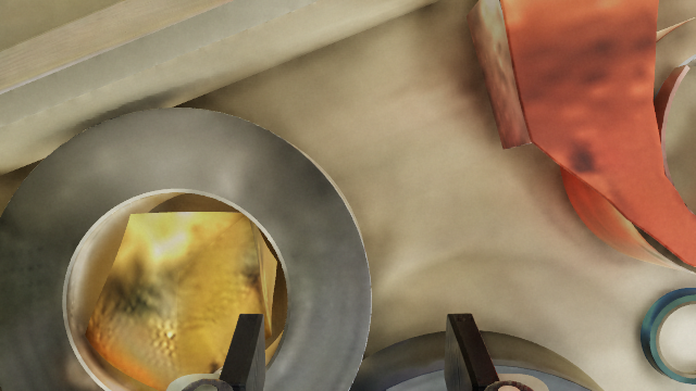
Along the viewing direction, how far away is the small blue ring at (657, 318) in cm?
28.1 cm or so.
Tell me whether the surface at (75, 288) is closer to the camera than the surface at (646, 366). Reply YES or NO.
YES
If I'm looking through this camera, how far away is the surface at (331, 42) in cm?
It's roughly 27.8 cm from the lens.
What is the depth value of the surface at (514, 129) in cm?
The camera is 25.7 cm from the surface at (514, 129).
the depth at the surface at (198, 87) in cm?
It's roughly 26.0 cm from the lens.
